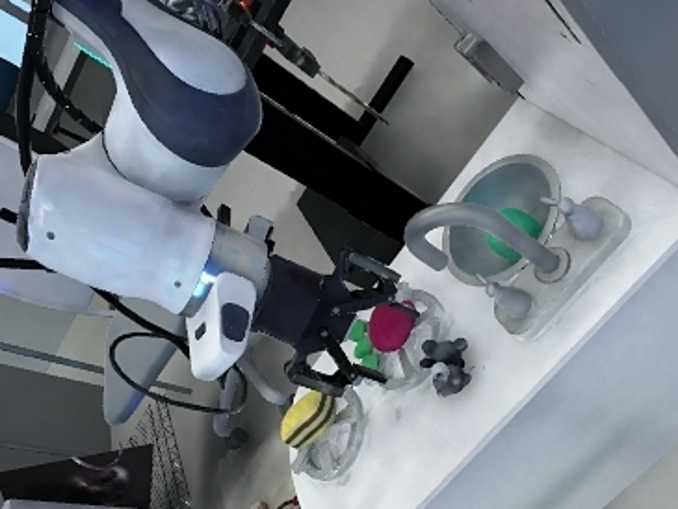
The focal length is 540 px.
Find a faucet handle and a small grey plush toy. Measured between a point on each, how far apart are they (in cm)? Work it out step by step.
Faucet handle: pixel (515, 307), depth ≈ 52.9 cm
Small grey plush toy: pixel (450, 378), depth ≈ 57.3 cm
Gap in the image plane ≈ 9.4 cm
Depth gap = 57.3 - 52.9 = 4.4 cm
Total distance = √(gap in the image plane² + depth gap²) = √(9.4² + 4.4²) = 10.4 cm
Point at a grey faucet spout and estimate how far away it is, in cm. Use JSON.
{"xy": [472, 210], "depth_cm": 44.9}
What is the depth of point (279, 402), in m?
1.548
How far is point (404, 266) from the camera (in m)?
0.729
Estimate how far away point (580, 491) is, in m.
0.752
